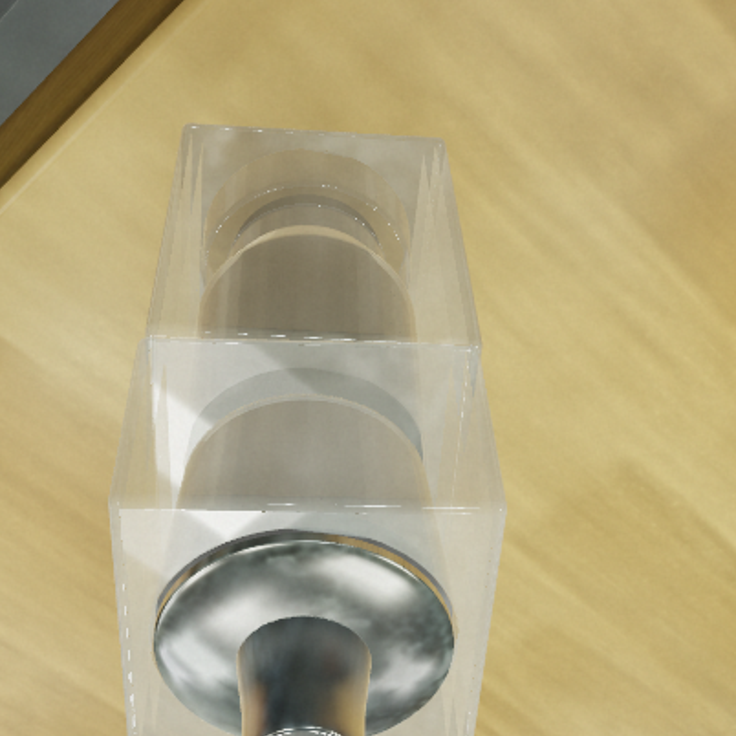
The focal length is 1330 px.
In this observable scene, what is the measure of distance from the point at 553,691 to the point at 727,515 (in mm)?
52

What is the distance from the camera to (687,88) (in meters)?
0.184

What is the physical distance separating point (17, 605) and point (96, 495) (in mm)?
31

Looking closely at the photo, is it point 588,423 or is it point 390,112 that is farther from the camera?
point 588,423

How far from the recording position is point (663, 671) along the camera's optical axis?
25.4cm

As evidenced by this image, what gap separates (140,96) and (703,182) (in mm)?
81

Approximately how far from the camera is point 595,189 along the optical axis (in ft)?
0.632

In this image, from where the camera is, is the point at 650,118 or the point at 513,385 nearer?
the point at 650,118

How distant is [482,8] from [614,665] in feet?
0.435

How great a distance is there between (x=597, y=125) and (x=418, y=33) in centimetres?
2.9

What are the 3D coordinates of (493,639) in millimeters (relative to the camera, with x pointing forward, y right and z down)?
(248, 23, 50)

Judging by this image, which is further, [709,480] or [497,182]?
[709,480]

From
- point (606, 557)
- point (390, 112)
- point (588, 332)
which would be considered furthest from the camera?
point (606, 557)

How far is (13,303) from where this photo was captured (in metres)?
0.201

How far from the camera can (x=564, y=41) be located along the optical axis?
7.05 inches

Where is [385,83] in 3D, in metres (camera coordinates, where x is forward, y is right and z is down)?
(0.182, 0.002, -0.039)

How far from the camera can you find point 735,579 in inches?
9.46

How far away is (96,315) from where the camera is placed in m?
0.202

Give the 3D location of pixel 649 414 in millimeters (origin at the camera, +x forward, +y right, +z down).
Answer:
(218, 45, 7)

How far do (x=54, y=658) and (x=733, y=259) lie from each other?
141 millimetres

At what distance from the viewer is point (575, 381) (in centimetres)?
21.3

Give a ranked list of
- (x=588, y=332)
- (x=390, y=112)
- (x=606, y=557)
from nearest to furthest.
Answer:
(x=390, y=112) < (x=588, y=332) < (x=606, y=557)

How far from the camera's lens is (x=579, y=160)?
19.0 centimetres
